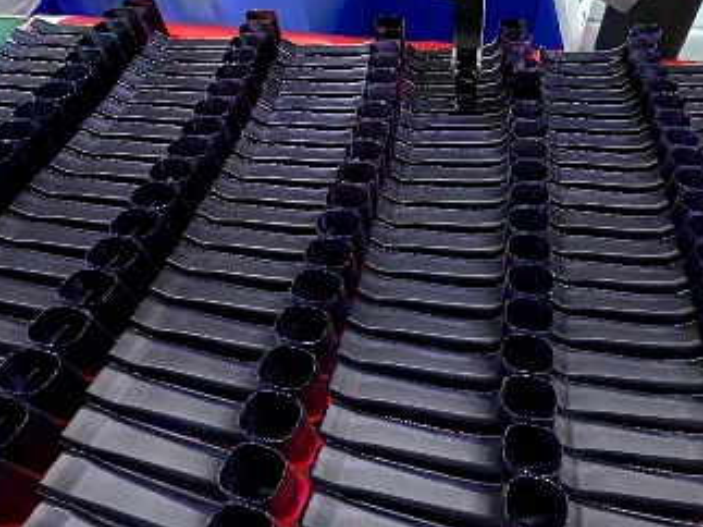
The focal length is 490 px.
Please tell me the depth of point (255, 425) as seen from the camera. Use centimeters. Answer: 32.0
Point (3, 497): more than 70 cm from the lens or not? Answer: No.
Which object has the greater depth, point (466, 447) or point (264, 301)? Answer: point (264, 301)
